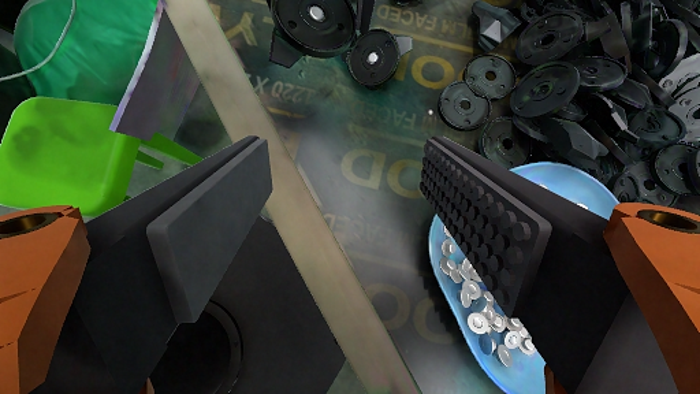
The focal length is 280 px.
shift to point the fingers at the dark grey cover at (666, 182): 0.25 meters to the right; 0.05 meters down.
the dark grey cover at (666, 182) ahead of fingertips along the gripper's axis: 0.09 meters.
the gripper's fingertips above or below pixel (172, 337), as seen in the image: Above.
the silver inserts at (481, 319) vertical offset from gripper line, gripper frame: 0.11 meters down.
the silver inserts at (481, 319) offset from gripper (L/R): 0.09 meters to the right.
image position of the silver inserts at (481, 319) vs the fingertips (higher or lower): Lower.
